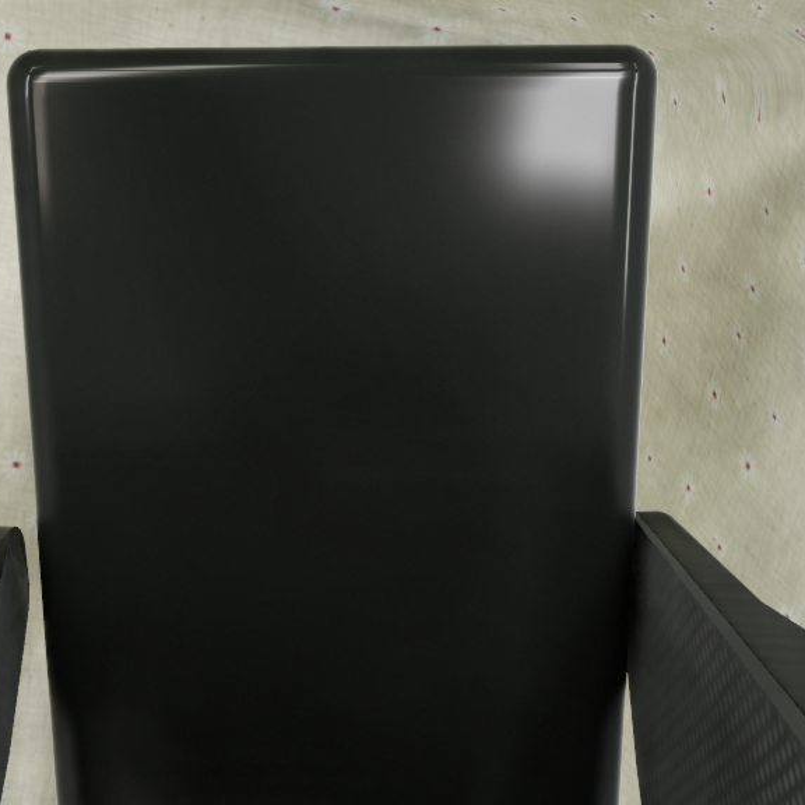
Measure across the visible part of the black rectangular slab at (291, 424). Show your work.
True size ≈ 7.2 cm
Endpoints: (29, 424), (640, 424)
Size in pixels = 640 - 29 = 611 px
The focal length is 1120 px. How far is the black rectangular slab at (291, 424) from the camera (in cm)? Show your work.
Distance from the camera = focal length · true size / size in pixels = 1120 · 7.2 / 611 = 13.2 cm
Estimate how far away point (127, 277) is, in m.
0.128
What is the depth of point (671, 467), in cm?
29.0
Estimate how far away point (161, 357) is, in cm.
13.0
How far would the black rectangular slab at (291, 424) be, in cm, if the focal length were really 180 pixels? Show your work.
Distance from the camera = focal length · true size / size in pixels = 180 · 7.2 / 611 = 2.1 cm
